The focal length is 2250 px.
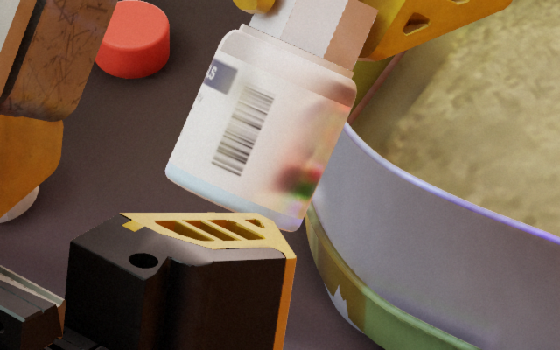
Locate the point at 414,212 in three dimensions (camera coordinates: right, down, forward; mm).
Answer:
(40, 11, 669)

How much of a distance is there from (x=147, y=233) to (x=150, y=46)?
345 mm

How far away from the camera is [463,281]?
676 mm

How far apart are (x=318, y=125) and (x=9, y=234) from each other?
234mm

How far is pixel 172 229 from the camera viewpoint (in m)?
0.474

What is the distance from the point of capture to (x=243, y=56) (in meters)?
0.535

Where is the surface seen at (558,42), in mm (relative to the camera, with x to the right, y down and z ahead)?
(101, -48, 818)

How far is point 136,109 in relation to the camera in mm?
792

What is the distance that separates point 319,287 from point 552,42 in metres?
0.147

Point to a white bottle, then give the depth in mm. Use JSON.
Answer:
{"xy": [261, 144], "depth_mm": 533}

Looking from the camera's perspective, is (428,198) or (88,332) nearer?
(88,332)

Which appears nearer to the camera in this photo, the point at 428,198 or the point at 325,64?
the point at 325,64

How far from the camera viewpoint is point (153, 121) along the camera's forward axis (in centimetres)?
78.8

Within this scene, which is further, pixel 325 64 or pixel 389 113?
pixel 389 113

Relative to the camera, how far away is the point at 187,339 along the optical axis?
17.93 inches

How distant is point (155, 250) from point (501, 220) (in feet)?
0.721

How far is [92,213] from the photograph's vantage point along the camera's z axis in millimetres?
755

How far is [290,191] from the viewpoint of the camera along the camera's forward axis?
0.538 m
